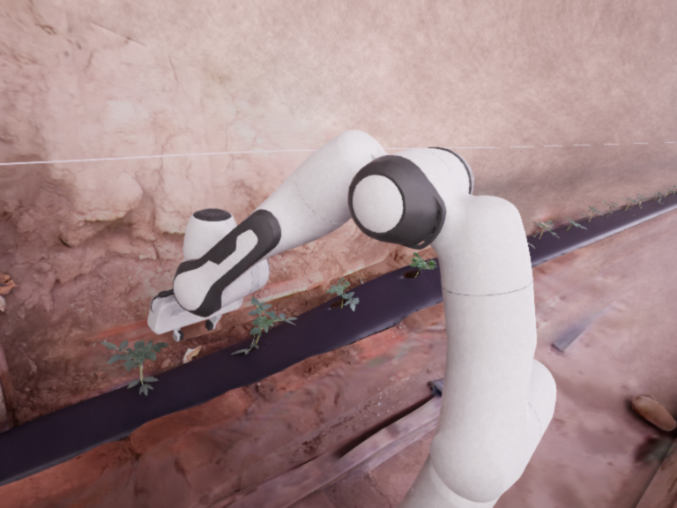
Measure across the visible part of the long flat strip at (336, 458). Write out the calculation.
Real span ≈ 6.6 cm
Endpoints: (329, 446), (344, 472)
Span in the image = √((344 − 329)² + (472 − 446)²) = 30 px
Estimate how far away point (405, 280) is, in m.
1.477
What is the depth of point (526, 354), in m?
0.551
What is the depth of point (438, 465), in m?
0.548
